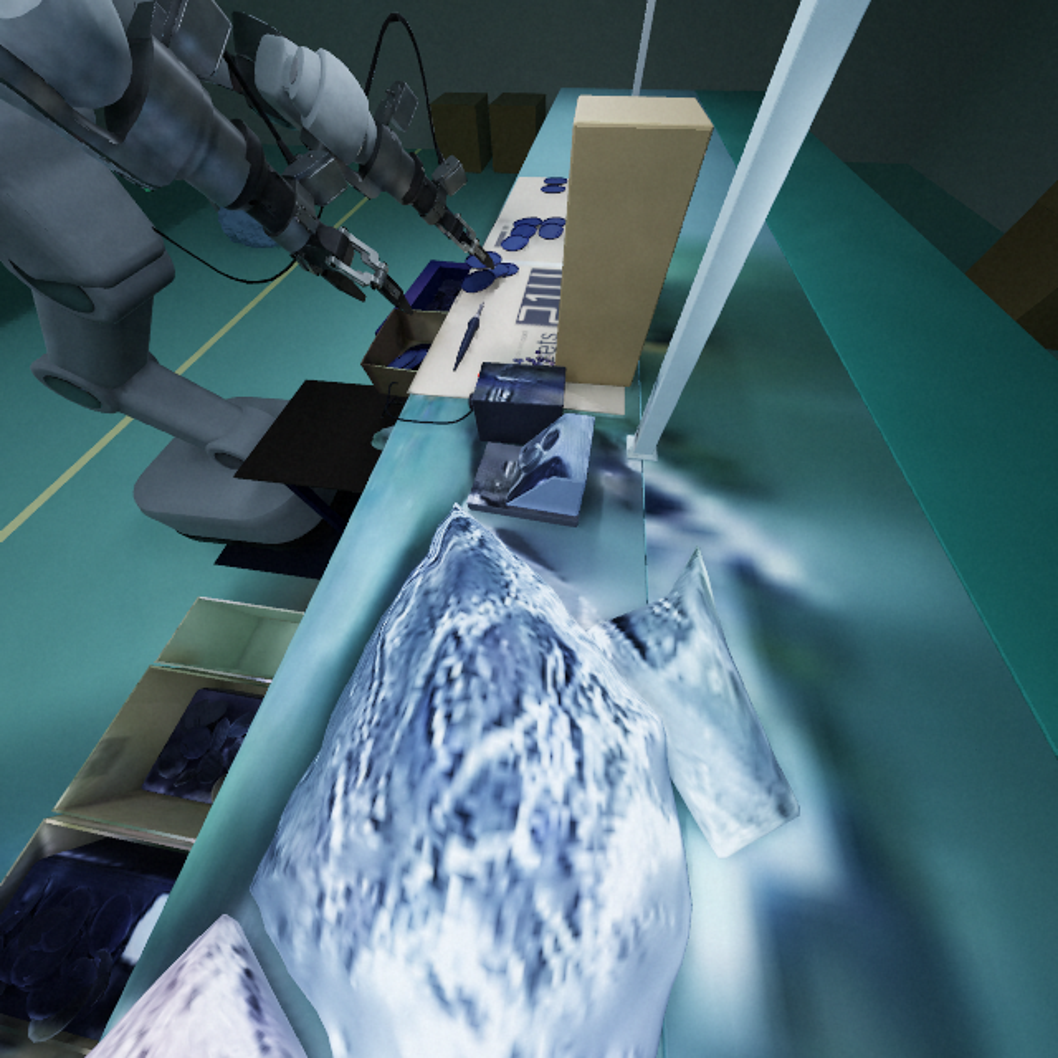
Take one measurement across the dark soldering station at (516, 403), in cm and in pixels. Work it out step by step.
True size ≈ 12.9 cm
Endpoints: (468, 401), (563, 406)
Apparent size = √((563 - 468)² + (406 - 401)²) = 95 px
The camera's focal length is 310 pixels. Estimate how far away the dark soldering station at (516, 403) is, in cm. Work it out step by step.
Depth = focal length · true size / apparent size = 310 · 12.9 / 95 = 42.1 cm
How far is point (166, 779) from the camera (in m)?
0.795
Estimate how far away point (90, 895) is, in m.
0.592
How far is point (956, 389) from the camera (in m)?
0.542
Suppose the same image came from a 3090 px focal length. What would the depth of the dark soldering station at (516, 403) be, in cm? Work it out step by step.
Depth = focal length · true size / apparent size = 3090 · 12.9 / 95 = 419.6 cm
